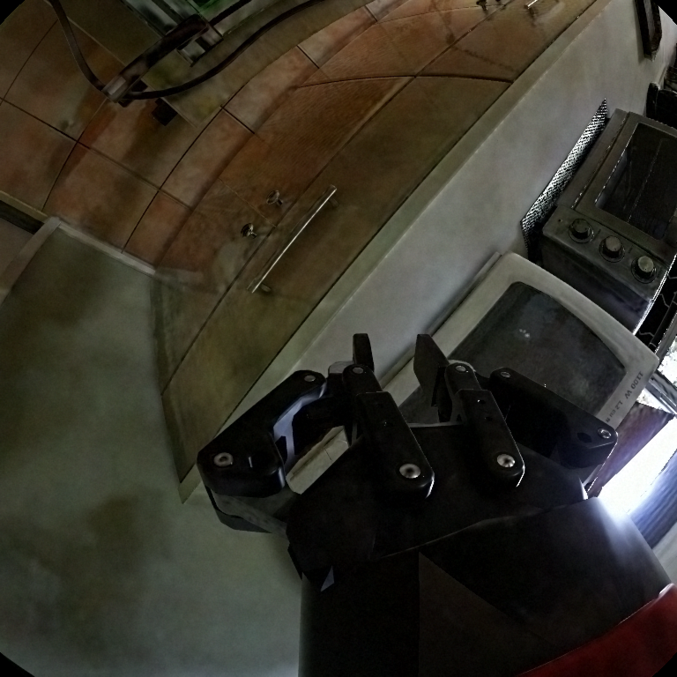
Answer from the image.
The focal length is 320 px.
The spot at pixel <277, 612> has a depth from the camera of 14.2 in.
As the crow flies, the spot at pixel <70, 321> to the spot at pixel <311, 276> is 22.8 in.
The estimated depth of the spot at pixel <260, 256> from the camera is 20.2 in.
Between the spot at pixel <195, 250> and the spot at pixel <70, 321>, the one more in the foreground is the spot at pixel <70, 321>.
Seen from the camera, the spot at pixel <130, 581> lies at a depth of 10.1 in.
